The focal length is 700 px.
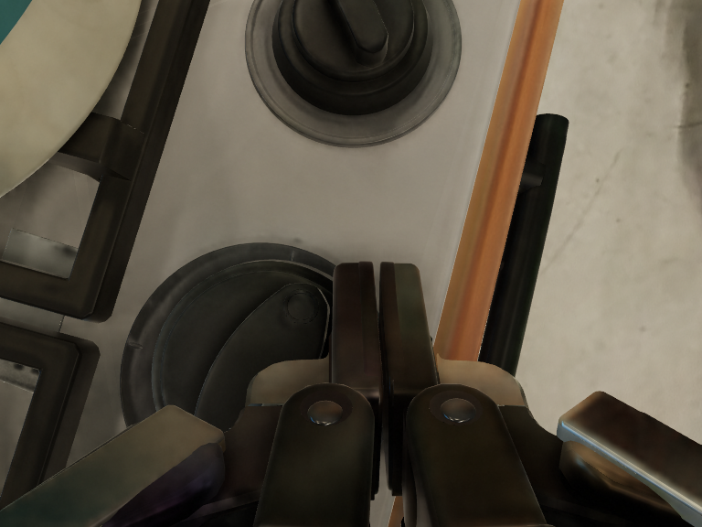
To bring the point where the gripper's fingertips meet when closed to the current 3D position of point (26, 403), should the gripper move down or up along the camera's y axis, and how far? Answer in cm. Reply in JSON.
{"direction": "down", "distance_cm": 2.1}

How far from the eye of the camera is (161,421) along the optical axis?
0.275ft

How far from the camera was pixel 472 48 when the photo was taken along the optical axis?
0.533 ft

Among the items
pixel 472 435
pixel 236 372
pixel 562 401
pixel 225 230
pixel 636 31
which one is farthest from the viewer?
pixel 636 31

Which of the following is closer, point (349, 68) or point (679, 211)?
point (349, 68)

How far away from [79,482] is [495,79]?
126 millimetres

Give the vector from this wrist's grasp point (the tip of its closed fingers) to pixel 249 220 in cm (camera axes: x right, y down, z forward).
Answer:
(-2.7, -1.9, 2.5)

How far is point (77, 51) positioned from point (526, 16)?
11.5cm

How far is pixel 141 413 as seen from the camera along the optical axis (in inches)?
5.86

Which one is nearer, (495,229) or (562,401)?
(495,229)

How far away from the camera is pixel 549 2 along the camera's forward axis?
0.592 ft

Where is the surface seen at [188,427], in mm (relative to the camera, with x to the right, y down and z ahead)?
(-19, 20, 83)

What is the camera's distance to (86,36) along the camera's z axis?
0.374ft

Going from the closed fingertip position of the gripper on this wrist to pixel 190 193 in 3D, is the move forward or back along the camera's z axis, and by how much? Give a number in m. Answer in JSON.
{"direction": "forward", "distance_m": 0.025}

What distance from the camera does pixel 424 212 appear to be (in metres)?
0.16

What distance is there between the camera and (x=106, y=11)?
0.12 m

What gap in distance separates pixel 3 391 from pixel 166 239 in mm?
48

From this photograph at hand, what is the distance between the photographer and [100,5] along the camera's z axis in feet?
0.38

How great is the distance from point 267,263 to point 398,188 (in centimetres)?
3.5

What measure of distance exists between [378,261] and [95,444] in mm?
73

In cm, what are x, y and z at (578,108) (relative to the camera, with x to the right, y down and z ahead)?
(25.0, -17.0, 76.8)

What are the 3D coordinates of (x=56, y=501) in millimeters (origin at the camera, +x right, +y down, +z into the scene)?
(-31, 25, 73)

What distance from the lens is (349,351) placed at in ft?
0.33

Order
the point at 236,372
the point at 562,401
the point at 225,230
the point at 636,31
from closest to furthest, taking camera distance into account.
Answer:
1. the point at 236,372
2. the point at 225,230
3. the point at 562,401
4. the point at 636,31

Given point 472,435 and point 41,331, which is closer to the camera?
point 472,435

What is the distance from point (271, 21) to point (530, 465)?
11.7 cm

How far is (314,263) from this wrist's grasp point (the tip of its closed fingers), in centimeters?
2.6
